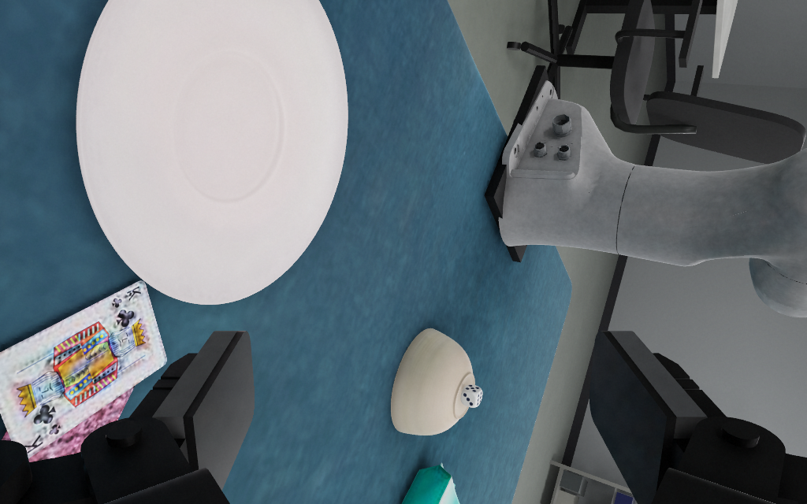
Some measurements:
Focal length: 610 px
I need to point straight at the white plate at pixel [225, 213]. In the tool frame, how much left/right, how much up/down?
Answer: left 11.0 cm; down 1.9 cm
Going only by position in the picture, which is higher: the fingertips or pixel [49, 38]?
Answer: pixel [49, 38]
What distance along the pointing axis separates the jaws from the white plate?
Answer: 22.8 cm
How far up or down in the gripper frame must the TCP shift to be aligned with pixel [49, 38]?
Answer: up 7.6 cm
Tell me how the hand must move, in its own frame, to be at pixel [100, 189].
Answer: left 14.5 cm; up 1.0 cm; forward 15.3 cm
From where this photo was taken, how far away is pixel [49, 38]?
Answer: 26.7 cm
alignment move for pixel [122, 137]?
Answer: left 13.9 cm; up 3.2 cm
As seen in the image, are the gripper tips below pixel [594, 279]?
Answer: yes
